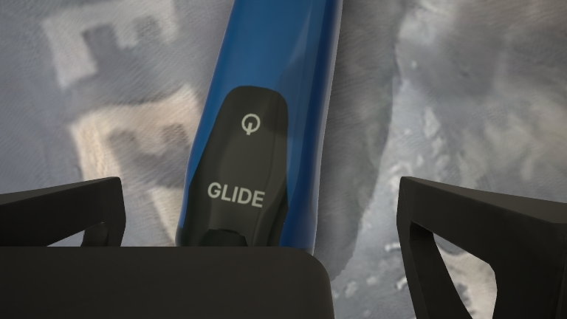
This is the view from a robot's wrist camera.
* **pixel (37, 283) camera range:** 6.0 cm
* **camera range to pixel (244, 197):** 18.3 cm
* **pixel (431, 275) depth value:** 12.5 cm
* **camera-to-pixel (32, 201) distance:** 9.6 cm
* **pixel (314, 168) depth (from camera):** 19.1 cm
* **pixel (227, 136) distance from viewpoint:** 18.8 cm
